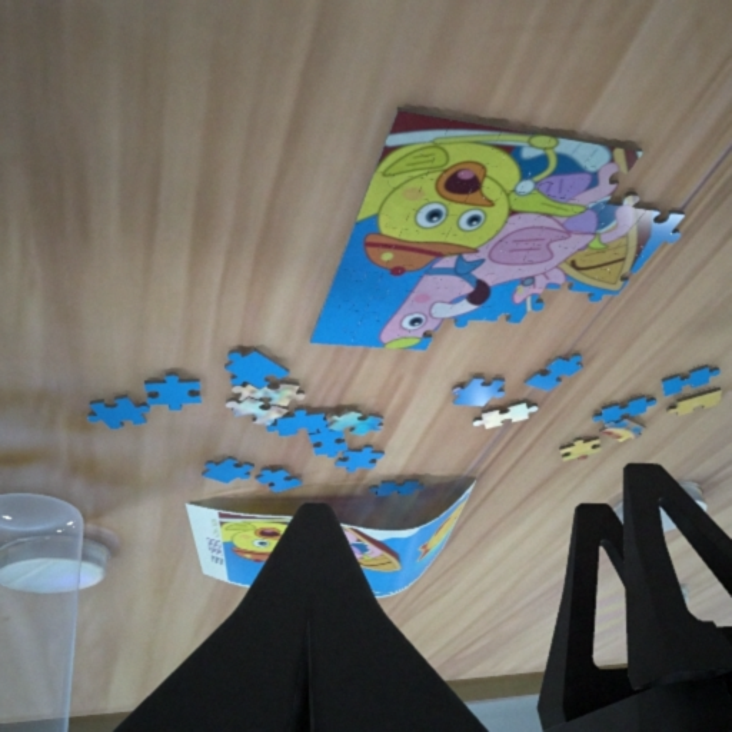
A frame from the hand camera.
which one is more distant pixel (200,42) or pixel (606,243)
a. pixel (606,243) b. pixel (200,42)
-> a
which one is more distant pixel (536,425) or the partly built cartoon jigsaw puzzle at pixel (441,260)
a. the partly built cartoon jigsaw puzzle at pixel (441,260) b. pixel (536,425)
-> b
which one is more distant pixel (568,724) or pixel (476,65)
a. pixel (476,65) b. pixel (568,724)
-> b
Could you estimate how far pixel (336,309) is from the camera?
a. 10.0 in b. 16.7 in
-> a
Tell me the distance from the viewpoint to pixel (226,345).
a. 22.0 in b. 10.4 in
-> b
